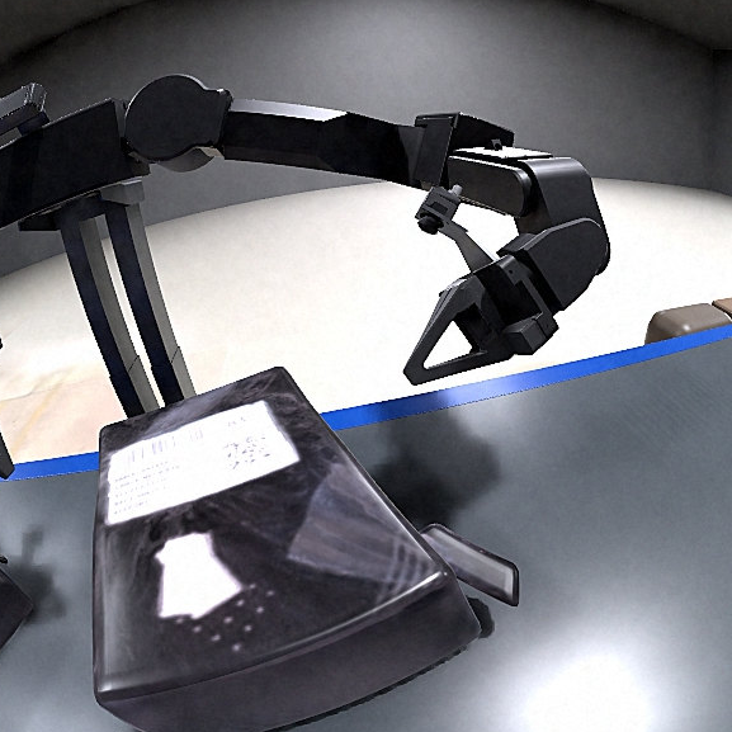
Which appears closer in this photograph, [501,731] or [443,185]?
[501,731]

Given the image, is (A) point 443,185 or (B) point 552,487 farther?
(A) point 443,185

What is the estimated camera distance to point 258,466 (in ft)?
0.935

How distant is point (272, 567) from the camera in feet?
0.692

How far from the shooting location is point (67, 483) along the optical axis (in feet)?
1.448

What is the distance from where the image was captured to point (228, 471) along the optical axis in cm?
28.3

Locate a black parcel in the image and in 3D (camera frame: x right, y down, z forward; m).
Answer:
(203, 495), at (-0.115, 0.091, 0.263)

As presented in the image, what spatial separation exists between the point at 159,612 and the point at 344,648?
10.4cm

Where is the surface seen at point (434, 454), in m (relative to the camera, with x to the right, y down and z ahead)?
(0.076, 0.099, 0.446)

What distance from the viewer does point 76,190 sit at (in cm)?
41.5

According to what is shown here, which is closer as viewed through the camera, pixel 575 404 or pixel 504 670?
pixel 504 670

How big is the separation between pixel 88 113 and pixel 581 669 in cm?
77.1

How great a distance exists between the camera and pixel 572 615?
0.839ft

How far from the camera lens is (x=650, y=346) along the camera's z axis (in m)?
0.587

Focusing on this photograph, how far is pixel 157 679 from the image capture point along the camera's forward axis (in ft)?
0.465

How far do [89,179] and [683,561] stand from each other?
795 mm

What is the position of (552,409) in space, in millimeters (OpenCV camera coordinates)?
(240, 55, 487)

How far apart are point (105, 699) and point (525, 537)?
0.347 meters
